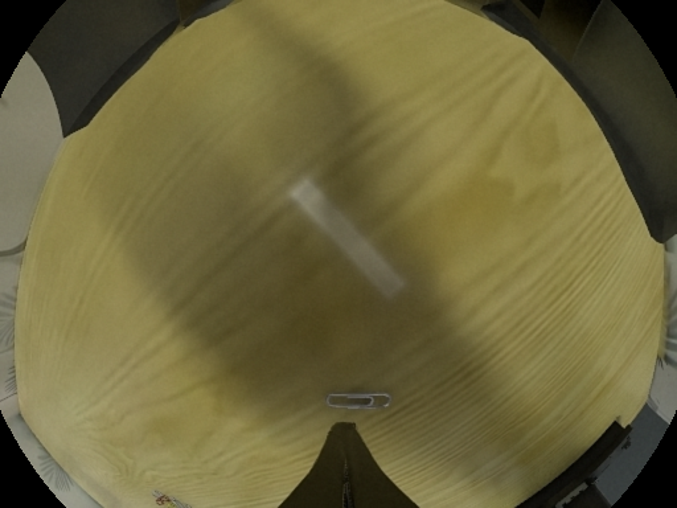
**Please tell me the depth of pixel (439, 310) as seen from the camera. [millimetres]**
Approximately 94 mm.

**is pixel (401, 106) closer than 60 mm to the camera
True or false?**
False.

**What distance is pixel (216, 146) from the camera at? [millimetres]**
Approximately 85 mm.

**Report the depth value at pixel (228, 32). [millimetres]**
Approximately 76 mm.

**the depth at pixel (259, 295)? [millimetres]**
Approximately 93 mm.

